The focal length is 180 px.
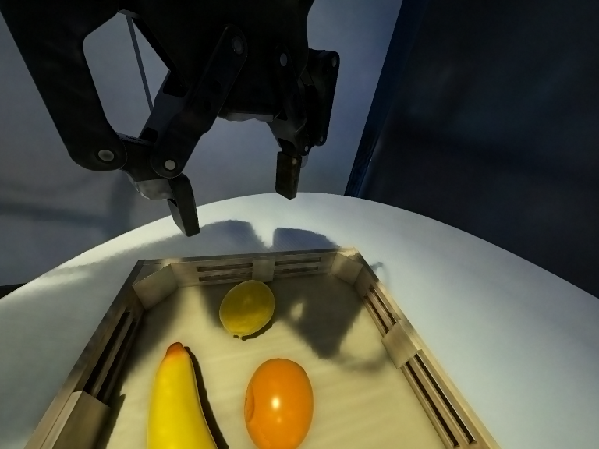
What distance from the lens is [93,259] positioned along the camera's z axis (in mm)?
271

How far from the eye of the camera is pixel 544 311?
32.3 centimetres

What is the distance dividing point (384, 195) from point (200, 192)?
101.3 centimetres

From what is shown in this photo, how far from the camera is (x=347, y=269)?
0.290m

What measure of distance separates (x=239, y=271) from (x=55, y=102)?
23.1 centimetres

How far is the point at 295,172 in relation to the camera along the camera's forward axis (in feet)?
0.488

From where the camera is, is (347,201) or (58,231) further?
(58,231)

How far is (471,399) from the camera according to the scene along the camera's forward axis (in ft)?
0.656

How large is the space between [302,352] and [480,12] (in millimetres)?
1152

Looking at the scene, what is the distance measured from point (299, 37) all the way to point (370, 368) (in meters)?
0.293

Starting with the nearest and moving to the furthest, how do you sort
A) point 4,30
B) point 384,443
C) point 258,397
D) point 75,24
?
point 75,24, point 258,397, point 384,443, point 4,30

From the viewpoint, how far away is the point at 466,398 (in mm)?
200

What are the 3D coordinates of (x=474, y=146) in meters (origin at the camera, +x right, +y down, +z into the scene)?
(0.638, -0.283, 0.667)

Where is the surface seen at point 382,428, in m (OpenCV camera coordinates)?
(0.076, 0.186, 0.167)

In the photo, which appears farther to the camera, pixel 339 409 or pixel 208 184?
pixel 208 184

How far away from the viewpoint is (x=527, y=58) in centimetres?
53.9

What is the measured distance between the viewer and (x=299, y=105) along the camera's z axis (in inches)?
4.37
